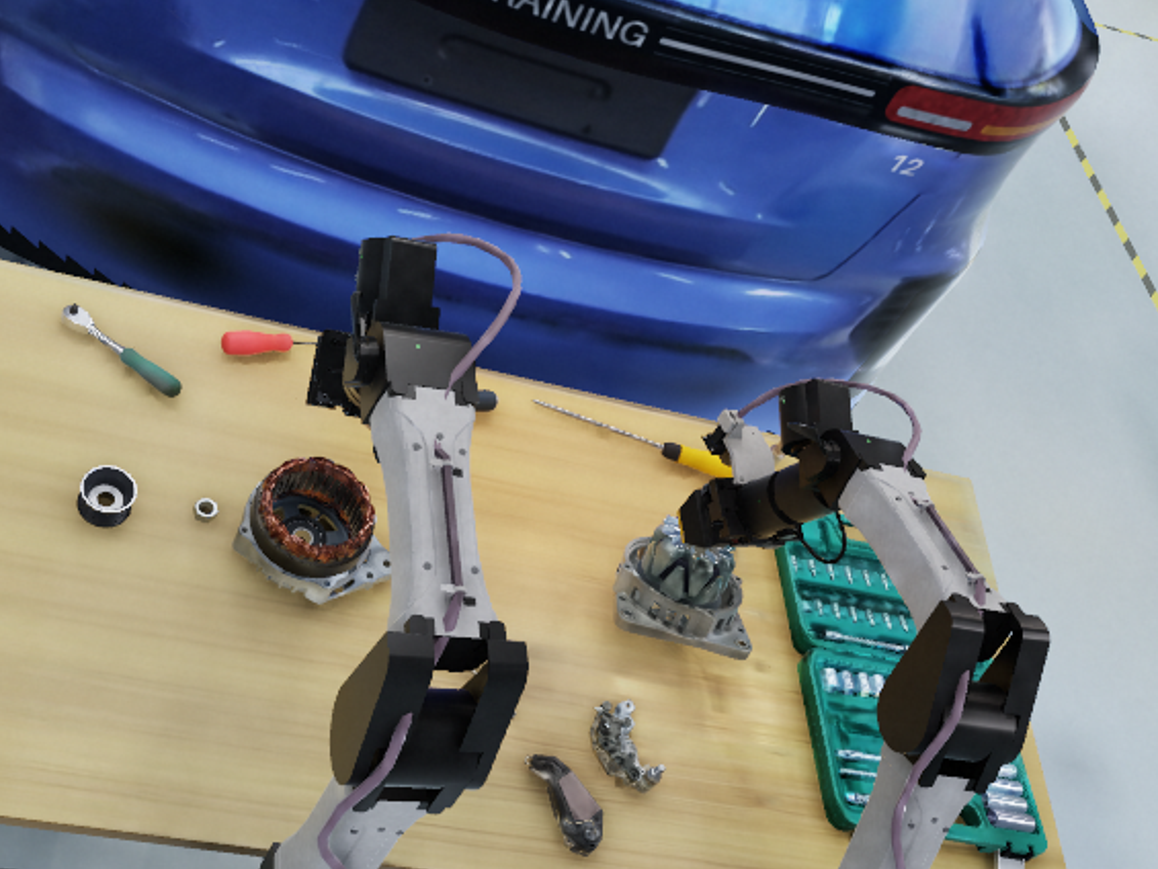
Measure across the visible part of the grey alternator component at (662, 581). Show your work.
True size ≈ 14.0 cm
Edges: (617, 570), (741, 602)
Size in pixels = √((741 - 617)² + (602 - 570)²) = 128 px
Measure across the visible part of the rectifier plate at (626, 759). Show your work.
True size ≈ 9.3 cm
Edges: (601, 705), (645, 793)
Size in pixels = √((645 - 601)² + (793 - 705)²) = 98 px
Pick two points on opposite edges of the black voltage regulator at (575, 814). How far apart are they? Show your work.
True size ≈ 9.4 cm
Edges: (549, 756), (592, 850)
Size in pixels = √((592 - 549)² + (850 - 756)²) = 103 px
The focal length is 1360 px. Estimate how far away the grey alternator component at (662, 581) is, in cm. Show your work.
Distance from the camera = focal length × true size / size in pixels = 1360 × 14.0 / 128 = 148.8 cm
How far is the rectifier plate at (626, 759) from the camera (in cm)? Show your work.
Distance from the camera = focal length × true size / size in pixels = 1360 × 9.3 / 98 = 129.1 cm
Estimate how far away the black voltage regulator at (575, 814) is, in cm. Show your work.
Distance from the camera = focal length × true size / size in pixels = 1360 × 9.4 / 103 = 124.1 cm
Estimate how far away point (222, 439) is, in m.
1.463
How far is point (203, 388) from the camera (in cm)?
149.9
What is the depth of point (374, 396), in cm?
93.8
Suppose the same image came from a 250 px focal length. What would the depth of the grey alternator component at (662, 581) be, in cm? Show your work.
Distance from the camera = focal length × true size / size in pixels = 250 × 14.0 / 128 = 27.3 cm
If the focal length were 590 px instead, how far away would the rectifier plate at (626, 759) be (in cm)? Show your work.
Distance from the camera = focal length × true size / size in pixels = 590 × 9.3 / 98 = 56.0 cm
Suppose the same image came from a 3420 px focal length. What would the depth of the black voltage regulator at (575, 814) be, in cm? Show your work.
Distance from the camera = focal length × true size / size in pixels = 3420 × 9.4 / 103 = 312.1 cm
